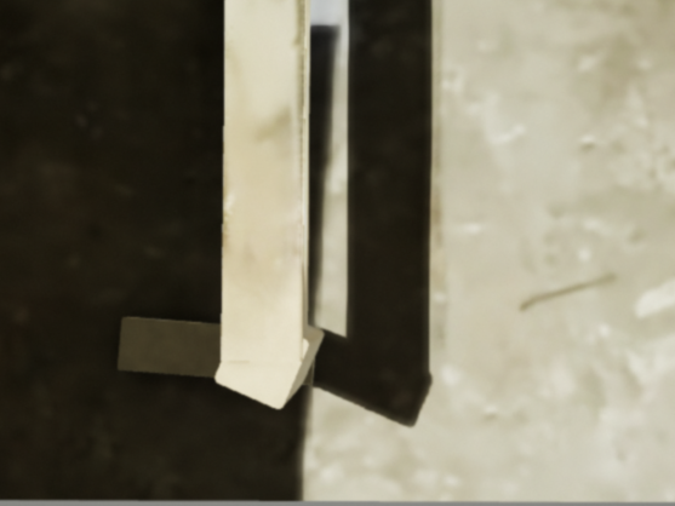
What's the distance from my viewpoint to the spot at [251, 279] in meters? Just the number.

0.492

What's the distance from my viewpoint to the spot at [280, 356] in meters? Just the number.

0.491

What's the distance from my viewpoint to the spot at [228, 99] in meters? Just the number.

0.496

